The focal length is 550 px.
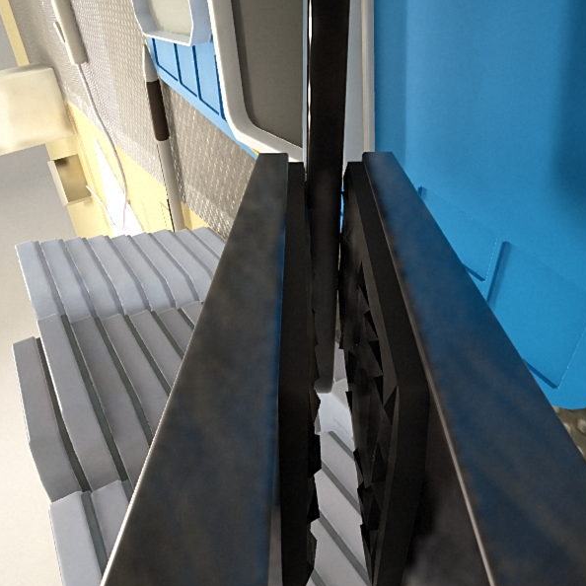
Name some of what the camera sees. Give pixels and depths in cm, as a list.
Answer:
- grey pen (151,93): 34.0 cm

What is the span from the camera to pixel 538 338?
0.465ft

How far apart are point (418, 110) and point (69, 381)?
0.499 feet

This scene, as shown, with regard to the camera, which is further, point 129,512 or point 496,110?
point 496,110

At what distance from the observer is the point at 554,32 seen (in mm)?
105

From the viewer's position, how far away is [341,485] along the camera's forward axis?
19.6cm

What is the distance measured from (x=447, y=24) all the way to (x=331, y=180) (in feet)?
0.28

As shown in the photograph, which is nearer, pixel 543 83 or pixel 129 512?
pixel 129 512

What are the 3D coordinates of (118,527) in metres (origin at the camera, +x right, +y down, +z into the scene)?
(-0.053, 0.072, 0.169)

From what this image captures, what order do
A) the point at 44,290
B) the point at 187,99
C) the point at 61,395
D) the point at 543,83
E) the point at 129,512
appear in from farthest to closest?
the point at 187,99, the point at 44,290, the point at 61,395, the point at 543,83, the point at 129,512

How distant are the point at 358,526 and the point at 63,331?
141mm

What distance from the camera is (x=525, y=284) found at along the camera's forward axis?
0.14 metres

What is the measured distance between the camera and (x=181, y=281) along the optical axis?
0.947 feet

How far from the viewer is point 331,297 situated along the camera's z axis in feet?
0.24

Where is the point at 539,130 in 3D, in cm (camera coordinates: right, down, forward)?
(5.2, -3.4, 11.7)

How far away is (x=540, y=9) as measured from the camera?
4.17 inches

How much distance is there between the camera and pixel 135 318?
26.2 cm

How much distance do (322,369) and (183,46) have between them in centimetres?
25.6
